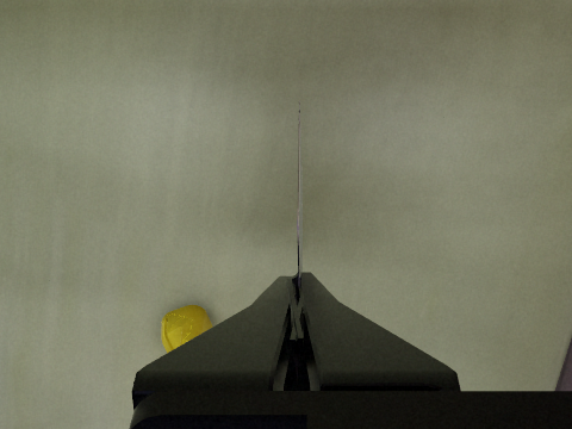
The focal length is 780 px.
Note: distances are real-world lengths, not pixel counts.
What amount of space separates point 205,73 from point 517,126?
15.6cm

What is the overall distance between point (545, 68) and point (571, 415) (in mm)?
300

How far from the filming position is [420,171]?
1.297 ft

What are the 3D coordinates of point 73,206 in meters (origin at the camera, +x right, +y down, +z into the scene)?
(-0.110, -0.004, 0.407)

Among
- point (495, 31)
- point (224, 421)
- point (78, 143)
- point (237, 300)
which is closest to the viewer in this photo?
point (224, 421)

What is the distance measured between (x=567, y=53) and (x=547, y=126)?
0.037 meters

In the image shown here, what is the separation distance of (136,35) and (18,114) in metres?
0.073

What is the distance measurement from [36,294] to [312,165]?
6.54 inches

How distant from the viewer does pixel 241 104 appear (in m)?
0.385

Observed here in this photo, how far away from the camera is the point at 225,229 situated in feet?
1.343

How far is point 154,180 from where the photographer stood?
0.400 m

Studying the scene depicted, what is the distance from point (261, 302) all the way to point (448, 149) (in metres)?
0.253

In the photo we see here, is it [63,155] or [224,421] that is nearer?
[224,421]

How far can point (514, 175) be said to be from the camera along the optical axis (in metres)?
0.395

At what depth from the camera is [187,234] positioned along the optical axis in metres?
0.411

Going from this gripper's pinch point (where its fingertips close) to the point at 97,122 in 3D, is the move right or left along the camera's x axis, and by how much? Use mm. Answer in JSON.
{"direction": "left", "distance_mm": 97}

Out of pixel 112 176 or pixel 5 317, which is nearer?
pixel 112 176

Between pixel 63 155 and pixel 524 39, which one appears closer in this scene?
pixel 524 39

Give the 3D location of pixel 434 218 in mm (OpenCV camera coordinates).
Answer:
(77, 2, 405)

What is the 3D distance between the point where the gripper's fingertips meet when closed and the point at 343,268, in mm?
226

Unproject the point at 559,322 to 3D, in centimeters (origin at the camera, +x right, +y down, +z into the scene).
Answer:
(15.0, 5.9, 42.5)

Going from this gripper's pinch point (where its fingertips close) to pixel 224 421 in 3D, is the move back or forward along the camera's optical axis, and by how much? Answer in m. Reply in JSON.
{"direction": "back", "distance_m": 0.085}

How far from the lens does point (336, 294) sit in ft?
1.384

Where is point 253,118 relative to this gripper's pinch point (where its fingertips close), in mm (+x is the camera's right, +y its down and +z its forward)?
(-19, -69, 195)

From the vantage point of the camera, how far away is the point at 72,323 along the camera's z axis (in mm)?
432

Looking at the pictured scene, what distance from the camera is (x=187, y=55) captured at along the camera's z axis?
1.237 feet

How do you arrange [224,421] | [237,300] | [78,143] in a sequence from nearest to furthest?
[224,421] → [78,143] → [237,300]
